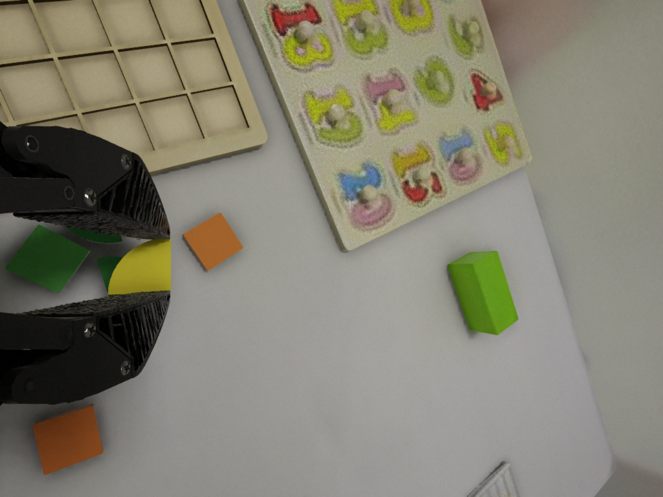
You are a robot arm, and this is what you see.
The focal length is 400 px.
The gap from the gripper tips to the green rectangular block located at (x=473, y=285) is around 9.2 in.
